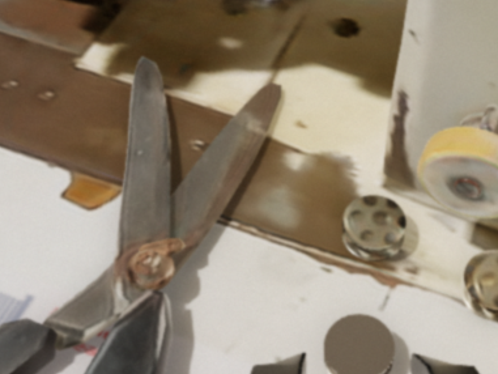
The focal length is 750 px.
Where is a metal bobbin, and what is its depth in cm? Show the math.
Pixel: (370, 353)
Endpoints: (324, 352), (394, 352)
Size in pixels = 394 - 324 = 70 px
True size ~ 2.4 cm
Distance from the camera = focal length * true size / size in pixels = 750 * 2.4 / 70 = 25.7 cm
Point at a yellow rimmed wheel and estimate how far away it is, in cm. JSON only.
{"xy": [497, 182], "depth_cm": 24.1}
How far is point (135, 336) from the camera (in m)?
0.254
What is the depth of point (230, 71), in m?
0.342
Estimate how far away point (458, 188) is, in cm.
25.0
